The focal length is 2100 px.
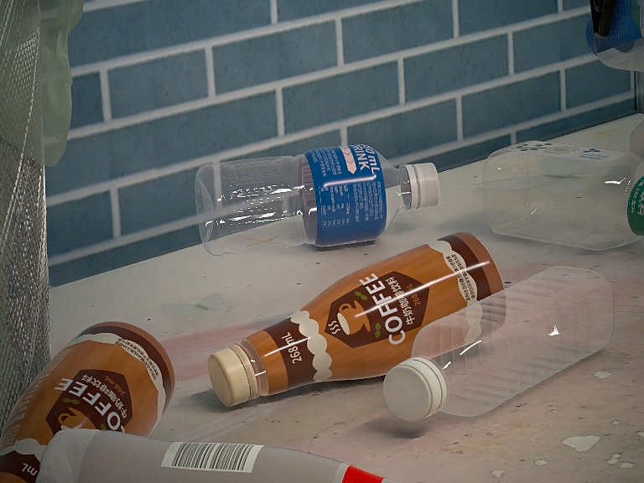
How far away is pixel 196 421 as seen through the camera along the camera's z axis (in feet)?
3.556

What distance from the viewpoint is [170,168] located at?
4.756 ft

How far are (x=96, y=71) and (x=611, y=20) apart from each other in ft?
1.563

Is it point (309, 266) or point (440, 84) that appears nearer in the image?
point (309, 266)

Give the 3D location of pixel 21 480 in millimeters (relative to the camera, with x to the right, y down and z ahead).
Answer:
(-132, 105, 925)

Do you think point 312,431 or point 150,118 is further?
point 150,118

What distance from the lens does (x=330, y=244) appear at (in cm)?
138.6

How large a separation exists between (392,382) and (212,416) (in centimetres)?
11.0

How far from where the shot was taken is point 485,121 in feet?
5.464

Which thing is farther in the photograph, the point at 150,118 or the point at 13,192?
the point at 150,118

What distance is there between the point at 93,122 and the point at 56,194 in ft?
0.179

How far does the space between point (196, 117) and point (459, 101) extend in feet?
0.880

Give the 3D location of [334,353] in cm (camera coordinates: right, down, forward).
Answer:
(0.6, 5.9, 109.9)

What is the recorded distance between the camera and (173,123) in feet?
4.739

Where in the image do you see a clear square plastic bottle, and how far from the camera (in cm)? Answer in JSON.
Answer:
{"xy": [594, 186], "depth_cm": 131.4}

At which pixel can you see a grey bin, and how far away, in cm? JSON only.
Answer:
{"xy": [38, 259], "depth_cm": 102.6}

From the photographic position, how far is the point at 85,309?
1297 millimetres

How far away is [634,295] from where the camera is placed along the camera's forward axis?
1.242 meters

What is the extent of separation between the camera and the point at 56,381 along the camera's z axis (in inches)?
38.45
